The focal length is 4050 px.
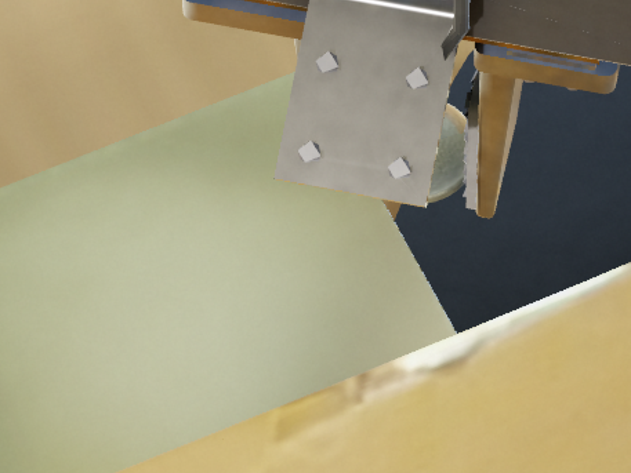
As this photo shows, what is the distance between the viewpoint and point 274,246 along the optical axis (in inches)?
61.60

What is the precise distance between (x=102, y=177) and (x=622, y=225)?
1.423ft

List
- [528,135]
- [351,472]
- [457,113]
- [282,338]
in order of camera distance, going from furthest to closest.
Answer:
[528,135], [282,338], [351,472], [457,113]

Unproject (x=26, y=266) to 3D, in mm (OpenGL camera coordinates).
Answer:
(-111, -12, -1561)

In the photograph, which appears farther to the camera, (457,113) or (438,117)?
(457,113)

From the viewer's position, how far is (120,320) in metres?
1.549

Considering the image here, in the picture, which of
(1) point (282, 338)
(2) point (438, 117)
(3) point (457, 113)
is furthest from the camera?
(1) point (282, 338)

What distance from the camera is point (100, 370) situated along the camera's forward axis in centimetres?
153.8

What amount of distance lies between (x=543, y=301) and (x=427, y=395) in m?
0.037

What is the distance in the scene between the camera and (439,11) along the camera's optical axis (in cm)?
70.6

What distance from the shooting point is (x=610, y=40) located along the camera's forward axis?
70.9 cm

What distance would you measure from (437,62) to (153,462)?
239 mm

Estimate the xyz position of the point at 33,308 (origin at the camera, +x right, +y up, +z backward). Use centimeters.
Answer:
(-10.8, -2.8, -155.2)

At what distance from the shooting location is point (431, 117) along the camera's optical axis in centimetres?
70.4

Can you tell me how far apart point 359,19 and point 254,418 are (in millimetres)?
235

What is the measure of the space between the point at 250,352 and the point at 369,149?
0.839 meters

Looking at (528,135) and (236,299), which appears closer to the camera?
(236,299)

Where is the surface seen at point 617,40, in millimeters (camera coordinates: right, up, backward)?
(53, 34, -708)

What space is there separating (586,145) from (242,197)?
0.428 m

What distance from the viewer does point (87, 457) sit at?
59.84 inches

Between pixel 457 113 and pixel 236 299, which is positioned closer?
pixel 457 113

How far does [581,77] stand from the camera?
72.7 centimetres

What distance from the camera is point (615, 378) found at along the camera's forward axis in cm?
93.0
